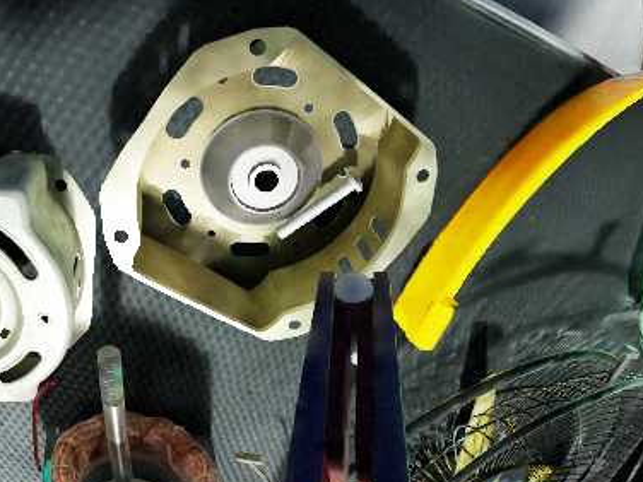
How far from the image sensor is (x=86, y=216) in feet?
0.596

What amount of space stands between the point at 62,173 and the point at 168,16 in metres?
0.063

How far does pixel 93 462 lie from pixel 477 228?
0.194 m

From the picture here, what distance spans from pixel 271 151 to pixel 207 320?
79 millimetres

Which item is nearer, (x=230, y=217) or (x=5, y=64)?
(x=5, y=64)

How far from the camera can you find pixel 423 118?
7.81 inches

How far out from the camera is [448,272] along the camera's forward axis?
22.1cm

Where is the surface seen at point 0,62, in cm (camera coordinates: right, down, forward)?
(-10.3, -5.4, 14.8)

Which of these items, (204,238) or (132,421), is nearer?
(204,238)

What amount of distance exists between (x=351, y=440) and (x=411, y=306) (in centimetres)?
9.7

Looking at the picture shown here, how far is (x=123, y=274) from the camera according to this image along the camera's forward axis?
0.198 meters

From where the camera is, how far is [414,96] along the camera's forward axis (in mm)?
193

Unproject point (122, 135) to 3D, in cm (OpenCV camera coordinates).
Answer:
(-6.6, -3.4, 17.2)

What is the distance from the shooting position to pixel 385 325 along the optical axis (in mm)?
109

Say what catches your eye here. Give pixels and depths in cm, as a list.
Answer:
- yellow curved band (609, 96): 20.0 cm

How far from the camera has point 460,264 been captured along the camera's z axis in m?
0.217

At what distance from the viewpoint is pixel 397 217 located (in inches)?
7.31

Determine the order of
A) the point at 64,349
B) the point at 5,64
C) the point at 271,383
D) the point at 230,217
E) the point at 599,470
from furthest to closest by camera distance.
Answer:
the point at 599,470 → the point at 271,383 → the point at 230,217 → the point at 64,349 → the point at 5,64
